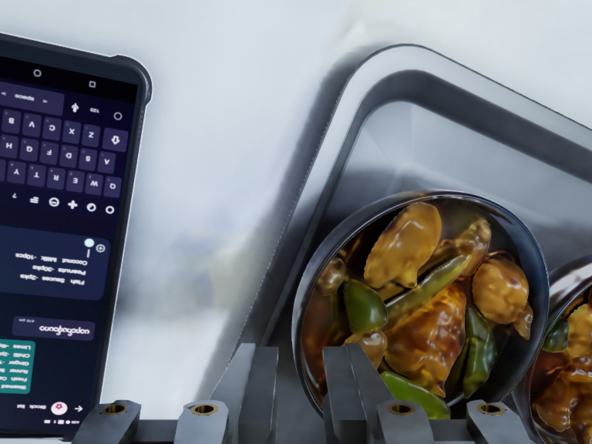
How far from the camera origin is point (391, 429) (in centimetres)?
11.2

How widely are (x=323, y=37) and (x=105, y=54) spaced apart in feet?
0.28

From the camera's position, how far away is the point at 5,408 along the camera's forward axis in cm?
23.2

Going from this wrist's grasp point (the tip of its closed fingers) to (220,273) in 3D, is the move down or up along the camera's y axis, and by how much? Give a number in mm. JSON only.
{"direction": "up", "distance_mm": 29}

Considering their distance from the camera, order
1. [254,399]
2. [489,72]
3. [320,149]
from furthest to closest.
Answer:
1. [489,72]
2. [320,149]
3. [254,399]

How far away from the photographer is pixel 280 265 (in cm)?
23.6

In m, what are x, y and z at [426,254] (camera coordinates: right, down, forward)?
(0.048, 0.012, 0.208)

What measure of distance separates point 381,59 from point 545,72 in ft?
0.30

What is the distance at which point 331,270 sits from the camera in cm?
20.2

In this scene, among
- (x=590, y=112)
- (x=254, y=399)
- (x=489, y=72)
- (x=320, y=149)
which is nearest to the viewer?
(x=254, y=399)

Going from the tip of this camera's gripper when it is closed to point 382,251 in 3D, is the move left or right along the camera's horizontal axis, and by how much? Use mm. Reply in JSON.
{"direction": "right", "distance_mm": 28}

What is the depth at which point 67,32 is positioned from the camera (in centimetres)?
20.7

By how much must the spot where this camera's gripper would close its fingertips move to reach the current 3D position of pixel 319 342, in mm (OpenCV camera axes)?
(8, -4, 38)

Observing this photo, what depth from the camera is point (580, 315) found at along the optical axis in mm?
238

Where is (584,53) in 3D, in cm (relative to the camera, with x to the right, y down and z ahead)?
(13.6, -7.9, 26.5)

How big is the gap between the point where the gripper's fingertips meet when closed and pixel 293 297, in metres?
0.08

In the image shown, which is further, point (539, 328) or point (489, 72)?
point (489, 72)

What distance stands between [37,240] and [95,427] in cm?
12.3

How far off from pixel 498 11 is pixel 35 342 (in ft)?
0.79

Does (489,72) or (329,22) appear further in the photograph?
(489,72)

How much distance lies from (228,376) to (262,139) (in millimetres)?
113

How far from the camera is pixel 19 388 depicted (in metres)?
0.23

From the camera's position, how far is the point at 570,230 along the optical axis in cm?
29.0

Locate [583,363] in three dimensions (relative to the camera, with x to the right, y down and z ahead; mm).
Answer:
(131, 64, 256)

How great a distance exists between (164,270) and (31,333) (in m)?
0.06

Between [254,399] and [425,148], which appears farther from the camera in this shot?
[425,148]

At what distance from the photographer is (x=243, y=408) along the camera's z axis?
136 millimetres
